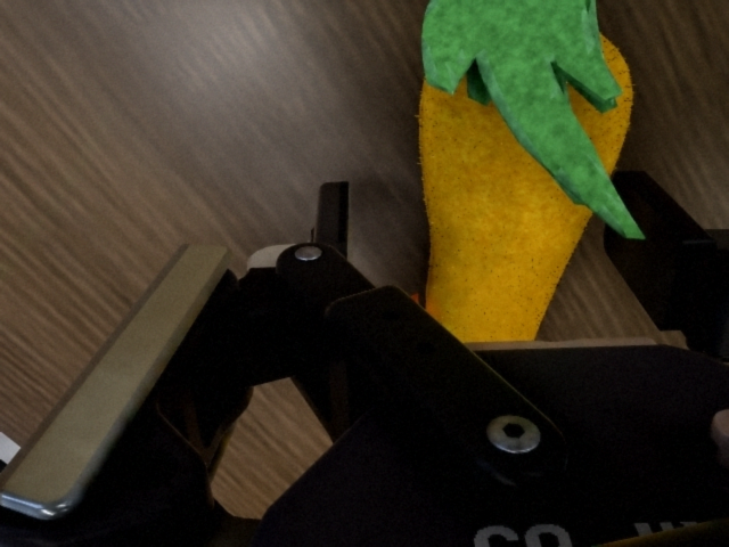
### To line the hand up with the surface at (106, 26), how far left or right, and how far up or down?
left by 8.8cm, then up by 4.1cm

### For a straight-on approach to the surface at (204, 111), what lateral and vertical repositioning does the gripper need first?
left by 6.7cm, then up by 2.1cm

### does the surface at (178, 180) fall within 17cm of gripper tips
yes

